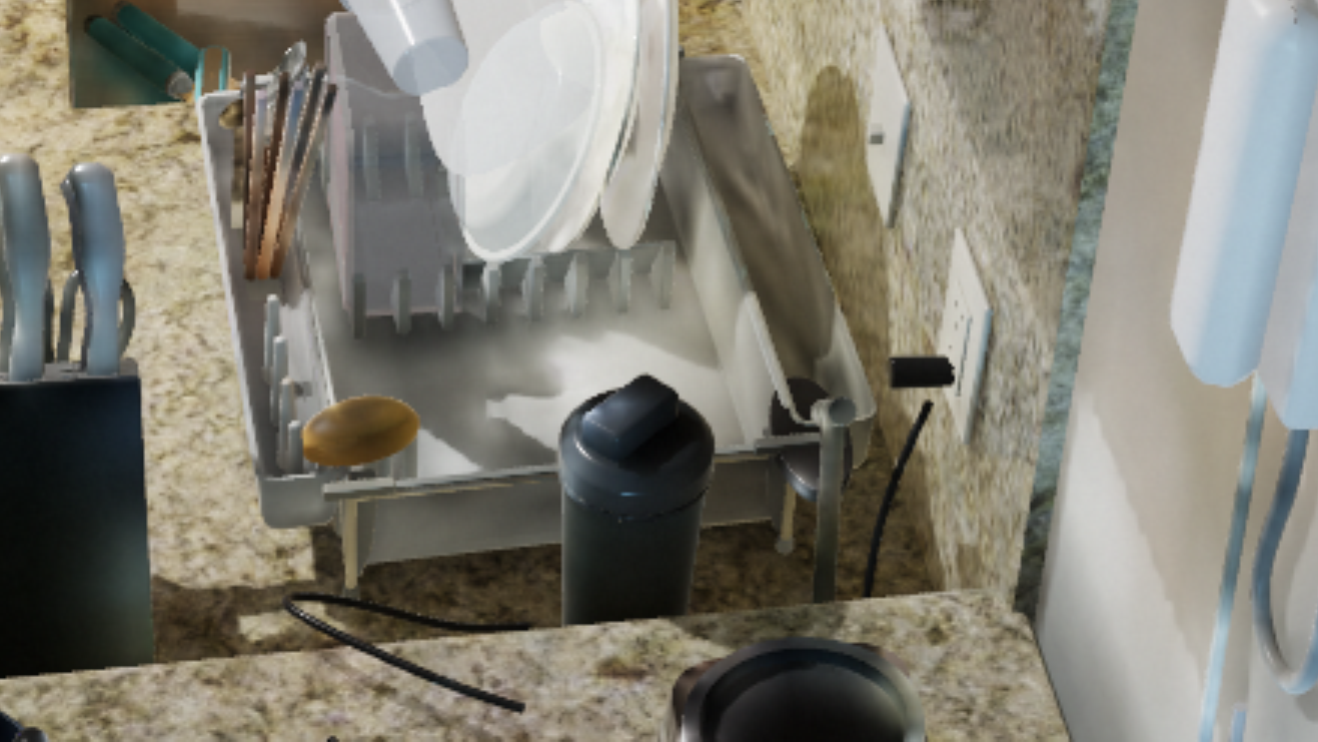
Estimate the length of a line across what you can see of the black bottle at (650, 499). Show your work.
Actual size ≈ 8.4 cm
Opposite edges: (561, 501), (705, 498)
Size in pixels = √((705 − 561)² + (501 − 498)²) = 144 px
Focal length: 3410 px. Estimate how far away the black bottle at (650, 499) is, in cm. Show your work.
Distance from the camera = focal length × actual size / size in pixels = 3410 × 8.4 / 144 = 198.9 cm
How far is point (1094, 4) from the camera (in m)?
1.774
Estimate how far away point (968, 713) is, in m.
1.935
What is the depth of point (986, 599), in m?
2.010
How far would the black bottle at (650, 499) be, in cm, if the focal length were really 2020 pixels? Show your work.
Distance from the camera = focal length × actual size / size in pixels = 2020 × 8.4 / 144 = 117.8 cm
